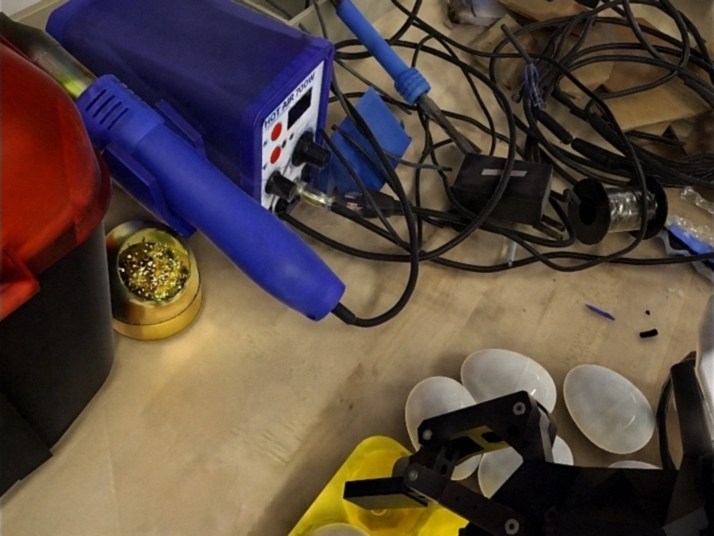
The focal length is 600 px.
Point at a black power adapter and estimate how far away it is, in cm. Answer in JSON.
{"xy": [531, 196], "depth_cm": 46.1}
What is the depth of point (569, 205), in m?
0.51
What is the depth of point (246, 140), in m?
0.35
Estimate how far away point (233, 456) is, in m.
0.36
